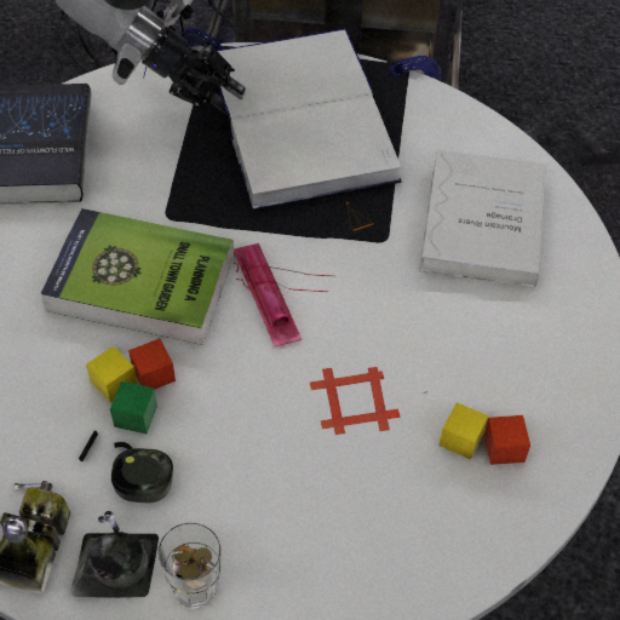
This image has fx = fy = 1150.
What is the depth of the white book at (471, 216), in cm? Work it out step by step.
Physical size ≈ 18.5 cm
Opposite edges: (427, 211), (542, 226)
Size in pixels = sqrt((542 - 427)^2 + (226 - 211)^2) = 116 px
Depth = focal length * physical size / size in pixels = 1150 * 18.5 / 116 = 183.4 cm
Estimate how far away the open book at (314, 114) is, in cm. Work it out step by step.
Physical size ≈ 26.0 cm
Opposite edges: (230, 130), (376, 104)
Size in pixels = sqrt((376 - 230)^2 + (130 - 104)^2) = 148 px
Depth = focal length * physical size / size in pixels = 1150 * 26.0 / 148 = 202.0 cm
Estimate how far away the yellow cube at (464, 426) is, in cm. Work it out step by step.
Physical size ≈ 6.6 cm
Opposite edges: (454, 451), (472, 409)
Size in pixels = sqrt((472 - 454)^2 + (451 - 409)^2) = 46 px
Depth = focal length * physical size / size in pixels = 1150 * 6.6 / 46 = 165.0 cm
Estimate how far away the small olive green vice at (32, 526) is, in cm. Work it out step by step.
Physical size ≈ 14.4 cm
Opposite edges: (12, 587), (47, 482)
Size in pixels = sqrt((47 - 12)^2 + (587 - 482)^2) = 111 px
Depth = focal length * physical size / size in pixels = 1150 * 14.4 / 111 = 149.2 cm
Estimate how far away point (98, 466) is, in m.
1.616
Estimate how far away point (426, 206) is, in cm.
191.0
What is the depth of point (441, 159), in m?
1.920
